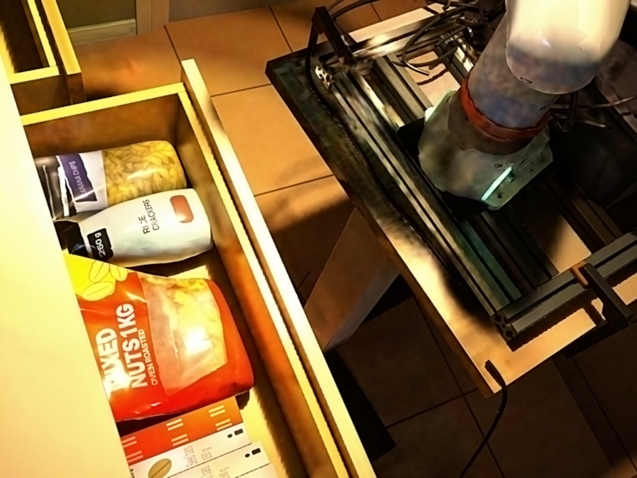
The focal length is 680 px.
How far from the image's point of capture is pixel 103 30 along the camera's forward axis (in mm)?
1975

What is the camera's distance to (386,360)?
1744 mm

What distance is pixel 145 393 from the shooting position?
0.800 metres

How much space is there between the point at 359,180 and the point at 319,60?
213 millimetres

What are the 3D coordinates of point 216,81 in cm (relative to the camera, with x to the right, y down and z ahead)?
(-30.5, -47.1, 202.9)

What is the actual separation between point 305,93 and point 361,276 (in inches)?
12.88

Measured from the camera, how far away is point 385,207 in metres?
1.026

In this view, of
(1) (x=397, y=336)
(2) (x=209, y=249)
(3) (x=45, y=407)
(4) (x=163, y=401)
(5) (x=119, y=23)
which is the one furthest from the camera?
(5) (x=119, y=23)

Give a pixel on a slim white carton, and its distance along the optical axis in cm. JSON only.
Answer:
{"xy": [235, 439], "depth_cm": 78.8}

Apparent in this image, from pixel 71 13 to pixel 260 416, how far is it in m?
1.451

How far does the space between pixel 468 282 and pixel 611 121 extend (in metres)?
0.306

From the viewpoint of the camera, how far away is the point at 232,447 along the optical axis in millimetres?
784

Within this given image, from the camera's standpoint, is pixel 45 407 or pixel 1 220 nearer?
pixel 45 407

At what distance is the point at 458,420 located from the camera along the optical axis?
1.712m

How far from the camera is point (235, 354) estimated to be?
2.804ft

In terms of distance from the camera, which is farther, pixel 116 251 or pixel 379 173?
pixel 379 173

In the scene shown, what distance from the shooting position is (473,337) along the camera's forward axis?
960 millimetres

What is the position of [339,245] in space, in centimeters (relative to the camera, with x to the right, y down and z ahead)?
(3.8, 1.2, 120.8)
